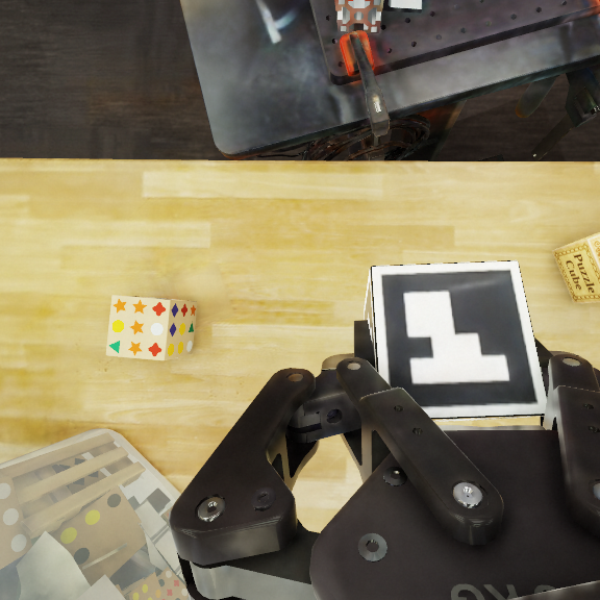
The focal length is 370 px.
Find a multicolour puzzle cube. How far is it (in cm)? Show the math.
Position in the image: (168, 319)
Endpoints: (149, 359), (154, 298)
Span in the image = sqrt((154 - 149)**2 + (359 - 298)**2) = 61 px
True span ~ 5.6 cm
Distance from the camera = focal length * true span / span in the image = 370 * 5.6 / 61 = 34.0 cm
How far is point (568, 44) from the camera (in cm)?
38.1
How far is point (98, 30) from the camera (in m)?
1.191
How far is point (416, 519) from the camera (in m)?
0.071
